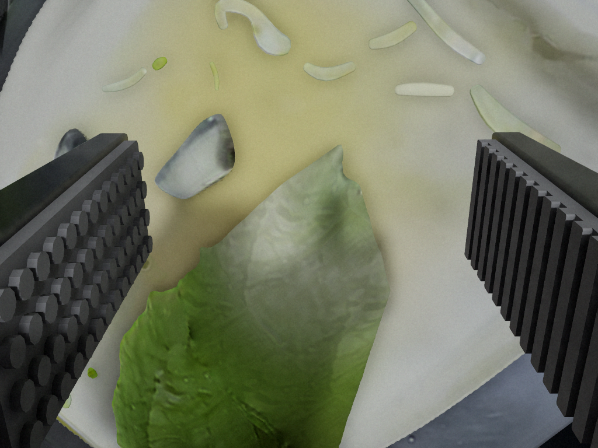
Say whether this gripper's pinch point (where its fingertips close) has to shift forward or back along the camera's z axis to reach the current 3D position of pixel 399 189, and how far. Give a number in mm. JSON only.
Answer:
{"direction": "forward", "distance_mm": 169}

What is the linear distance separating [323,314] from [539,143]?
189 millimetres

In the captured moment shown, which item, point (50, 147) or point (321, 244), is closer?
point (321, 244)

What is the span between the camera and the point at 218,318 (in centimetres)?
28.0

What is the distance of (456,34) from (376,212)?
87mm

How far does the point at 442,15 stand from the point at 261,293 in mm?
150

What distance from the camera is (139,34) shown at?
0.279 m

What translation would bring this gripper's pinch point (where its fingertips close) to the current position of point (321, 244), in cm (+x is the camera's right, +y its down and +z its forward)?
(0.8, 1.5, 15.9)

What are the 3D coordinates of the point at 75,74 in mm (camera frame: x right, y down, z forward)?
(-112, -75, 288)

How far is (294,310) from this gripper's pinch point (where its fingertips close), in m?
0.169

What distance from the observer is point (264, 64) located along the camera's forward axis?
0.272 meters

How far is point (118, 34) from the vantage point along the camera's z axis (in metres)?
0.280

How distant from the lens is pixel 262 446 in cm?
29.0

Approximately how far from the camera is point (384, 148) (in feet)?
0.891

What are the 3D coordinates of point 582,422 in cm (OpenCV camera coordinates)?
(3.0, 2.1, 6.2)

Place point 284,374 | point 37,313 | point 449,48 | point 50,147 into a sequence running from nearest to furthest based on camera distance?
point 37,313
point 449,48
point 284,374
point 50,147

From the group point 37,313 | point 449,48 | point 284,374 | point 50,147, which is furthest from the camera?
point 50,147

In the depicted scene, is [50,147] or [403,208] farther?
[50,147]

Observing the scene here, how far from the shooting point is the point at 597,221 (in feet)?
0.208

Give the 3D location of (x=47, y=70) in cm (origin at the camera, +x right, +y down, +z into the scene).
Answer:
(-12.6, -7.7, 28.9)

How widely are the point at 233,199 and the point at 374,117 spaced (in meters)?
0.080

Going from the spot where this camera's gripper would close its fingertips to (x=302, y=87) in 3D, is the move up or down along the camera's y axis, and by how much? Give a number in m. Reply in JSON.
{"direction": "up", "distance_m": 0.058}

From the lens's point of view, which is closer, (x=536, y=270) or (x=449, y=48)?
(x=536, y=270)

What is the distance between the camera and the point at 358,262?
27.0 centimetres

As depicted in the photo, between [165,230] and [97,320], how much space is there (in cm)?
22.6

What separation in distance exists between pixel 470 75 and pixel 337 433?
0.188m

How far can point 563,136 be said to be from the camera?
0.846 ft
